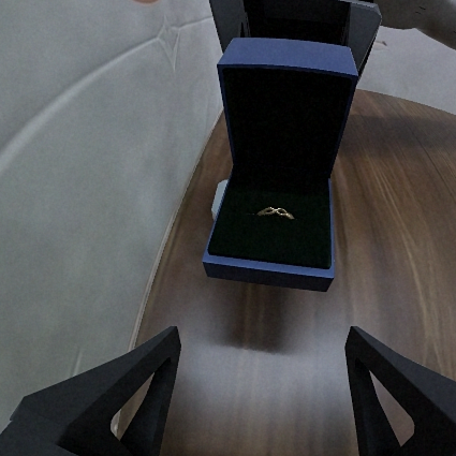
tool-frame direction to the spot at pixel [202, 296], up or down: down
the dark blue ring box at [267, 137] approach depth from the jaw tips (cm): 6.5
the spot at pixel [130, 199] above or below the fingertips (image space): above
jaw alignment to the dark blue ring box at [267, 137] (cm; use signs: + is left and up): (-0.1, 8.3)
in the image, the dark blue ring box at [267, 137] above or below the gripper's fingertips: above
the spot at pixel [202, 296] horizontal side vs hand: left
